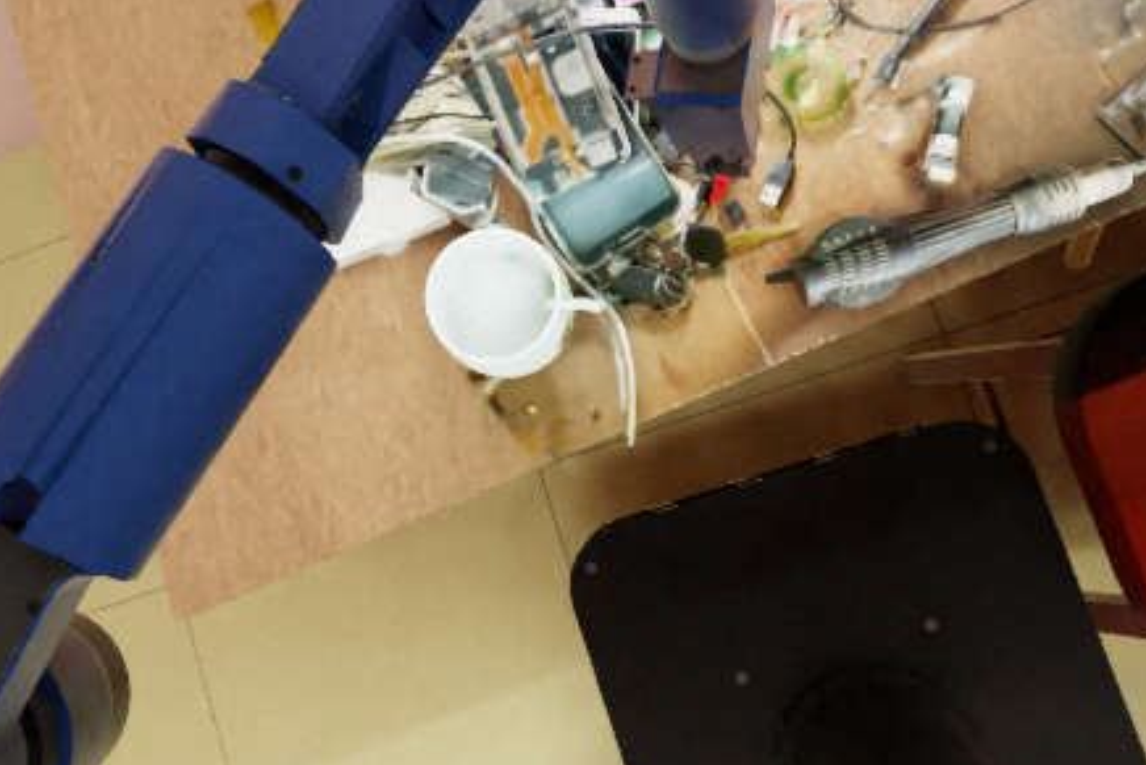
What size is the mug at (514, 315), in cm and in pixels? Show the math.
True span ~ 10.3 cm
Endpoints: (446, 247), (556, 357)
Apparent span = sqrt((556 - 446)**2 + (357 - 247)**2) = 156 px
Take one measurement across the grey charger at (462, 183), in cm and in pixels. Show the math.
True span ~ 5.4 cm
Endpoints: (426, 165), (496, 200)
Apparent span = sqrt((496 - 426)**2 + (200 - 165)**2) = 78 px
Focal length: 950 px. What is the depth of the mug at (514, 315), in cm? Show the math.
Depth = focal length * true span / apparent span = 950 * 10.3 / 156 = 62.7 cm
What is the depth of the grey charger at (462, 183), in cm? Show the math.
Depth = focal length * true span / apparent span = 950 * 5.4 / 78 = 65.8 cm
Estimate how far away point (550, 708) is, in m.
1.378
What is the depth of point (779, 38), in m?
0.648
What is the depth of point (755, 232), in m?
0.643
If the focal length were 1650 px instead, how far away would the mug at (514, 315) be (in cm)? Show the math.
Depth = focal length * true span / apparent span = 1650 * 10.3 / 156 = 108.9 cm
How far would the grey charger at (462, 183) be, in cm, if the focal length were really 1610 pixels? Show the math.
Depth = focal length * true span / apparent span = 1610 * 5.4 / 78 = 111.5 cm
